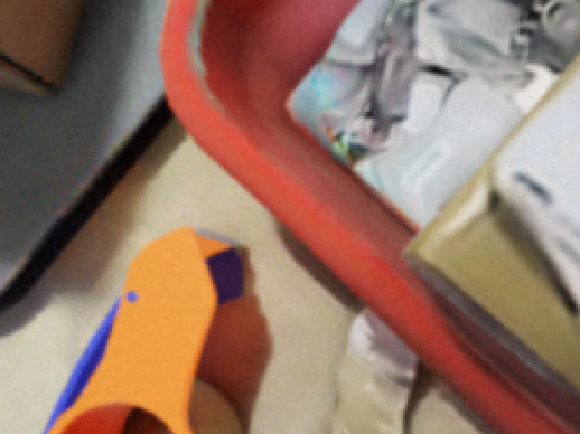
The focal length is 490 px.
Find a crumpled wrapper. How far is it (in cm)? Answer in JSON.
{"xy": [388, 365], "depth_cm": 23.5}
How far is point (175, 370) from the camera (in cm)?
21.7
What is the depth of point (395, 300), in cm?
16.5
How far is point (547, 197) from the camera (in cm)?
12.2
